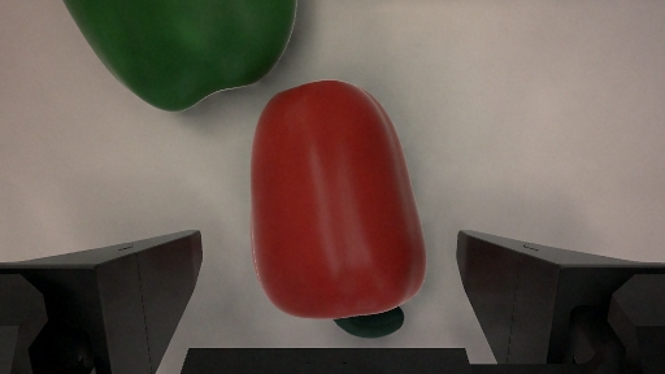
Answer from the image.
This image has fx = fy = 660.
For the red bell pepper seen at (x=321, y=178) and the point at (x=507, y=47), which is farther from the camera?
The point at (x=507, y=47), by depth.
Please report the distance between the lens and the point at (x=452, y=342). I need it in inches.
I'd estimate 10.2 in.
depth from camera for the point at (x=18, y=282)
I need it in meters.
0.131 m.
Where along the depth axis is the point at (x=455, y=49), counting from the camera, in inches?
About 9.4 in.
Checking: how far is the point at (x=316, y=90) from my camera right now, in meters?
Roughly 0.203 m.
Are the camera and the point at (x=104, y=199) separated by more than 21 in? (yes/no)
no
